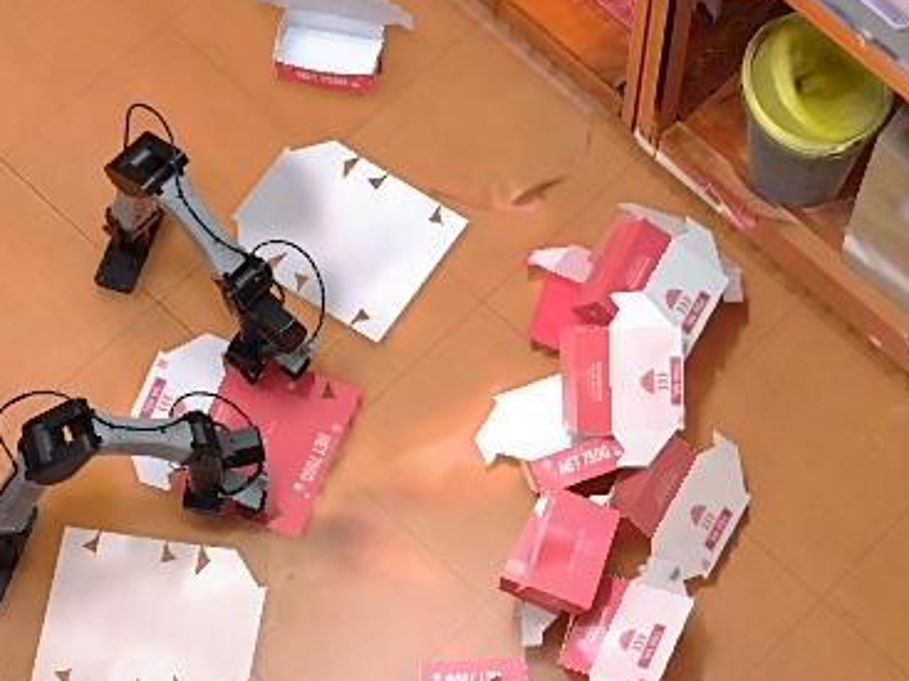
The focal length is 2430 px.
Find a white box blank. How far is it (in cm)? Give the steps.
Position in the image: (390, 246)
Edges: (260, 183), (422, 282)
Span in the image = sqrt((422 - 260)^2 + (282 - 183)^2) = 190 px
Actual span: about 34.7 cm
Depth = focal length * actual span / span in the image = 2430 * 34.7 / 190 = 443.8 cm
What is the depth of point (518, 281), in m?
4.31
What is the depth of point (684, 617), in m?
3.93
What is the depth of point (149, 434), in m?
3.79
